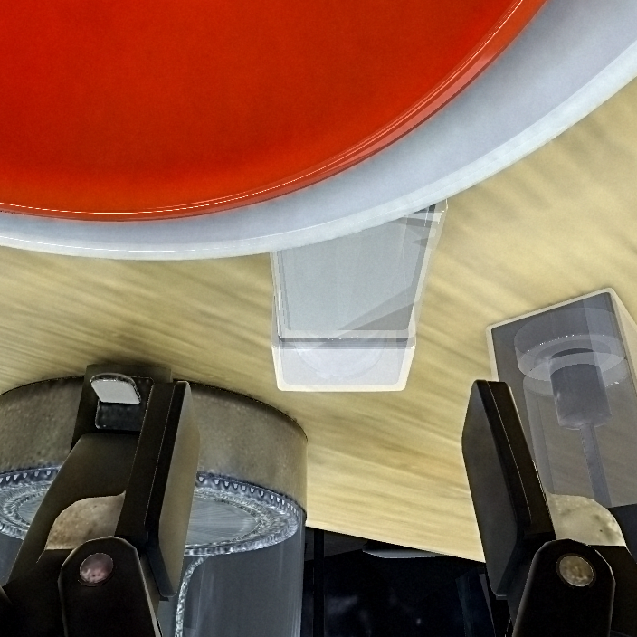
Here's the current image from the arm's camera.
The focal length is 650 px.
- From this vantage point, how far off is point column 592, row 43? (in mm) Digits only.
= 81
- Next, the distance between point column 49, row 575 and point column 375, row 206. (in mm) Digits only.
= 78
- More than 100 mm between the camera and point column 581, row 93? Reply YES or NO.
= NO
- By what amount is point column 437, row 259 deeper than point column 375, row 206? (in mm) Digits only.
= 95
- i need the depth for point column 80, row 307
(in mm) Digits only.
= 221
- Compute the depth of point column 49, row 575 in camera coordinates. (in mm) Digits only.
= 103
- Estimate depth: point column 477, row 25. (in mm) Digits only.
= 70
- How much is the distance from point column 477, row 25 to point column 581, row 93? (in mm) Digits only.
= 21
